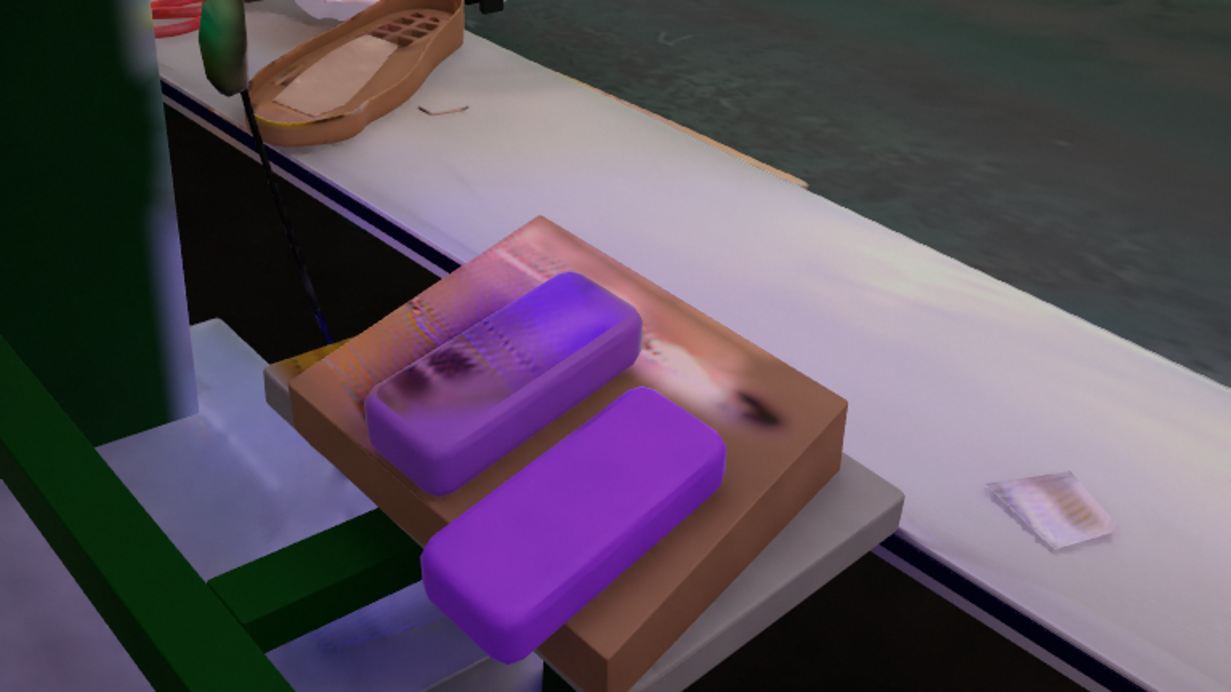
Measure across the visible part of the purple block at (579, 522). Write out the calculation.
Physical size ≈ 5.2 cm
Endpoints: (528, 464), (623, 573)
Size in the image = sqrt((623 - 528)^2 + (573 - 464)^2) = 145 px
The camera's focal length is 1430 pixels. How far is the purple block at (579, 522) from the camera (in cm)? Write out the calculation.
Depth = focal length * physical size / size in the image = 1430 * 5.2 / 145 = 51.3 cm
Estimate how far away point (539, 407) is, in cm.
55.2
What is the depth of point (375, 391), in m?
0.544
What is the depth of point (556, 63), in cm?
125.7
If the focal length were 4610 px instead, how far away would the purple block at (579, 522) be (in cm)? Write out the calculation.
Depth = focal length * physical size / size in the image = 4610 * 5.2 / 145 = 165.3 cm
